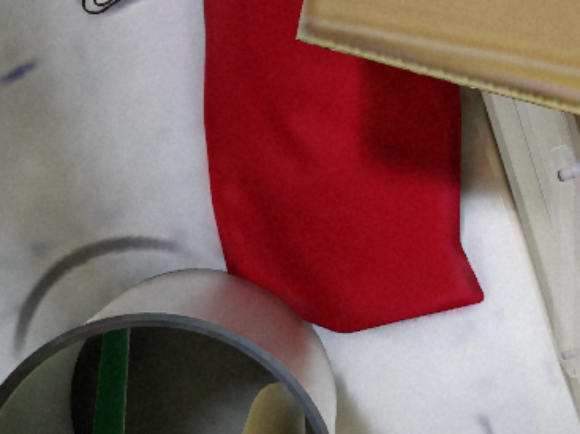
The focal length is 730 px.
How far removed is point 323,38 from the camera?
0.542 ft

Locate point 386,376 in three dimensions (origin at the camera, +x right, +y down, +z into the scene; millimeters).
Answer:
(34, 56, 250)

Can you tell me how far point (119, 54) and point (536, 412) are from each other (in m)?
0.19

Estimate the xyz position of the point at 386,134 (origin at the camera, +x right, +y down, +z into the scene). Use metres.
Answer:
(0.029, -0.025, 0.224)

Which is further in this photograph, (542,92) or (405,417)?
(405,417)

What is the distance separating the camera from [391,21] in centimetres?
16.9

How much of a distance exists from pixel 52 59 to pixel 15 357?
0.10 m

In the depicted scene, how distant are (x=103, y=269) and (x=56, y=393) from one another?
45mm

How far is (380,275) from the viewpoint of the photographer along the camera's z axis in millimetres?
237

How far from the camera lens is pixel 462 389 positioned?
25.0 centimetres

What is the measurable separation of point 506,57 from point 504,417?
13.4cm

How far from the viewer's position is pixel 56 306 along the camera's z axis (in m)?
0.25

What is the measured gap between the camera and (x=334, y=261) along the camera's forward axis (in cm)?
23.6

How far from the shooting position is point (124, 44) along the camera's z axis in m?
0.24

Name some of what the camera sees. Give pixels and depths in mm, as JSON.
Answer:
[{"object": "green stick", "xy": [116, 360], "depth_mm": 224}]

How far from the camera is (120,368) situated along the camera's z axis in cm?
22.2
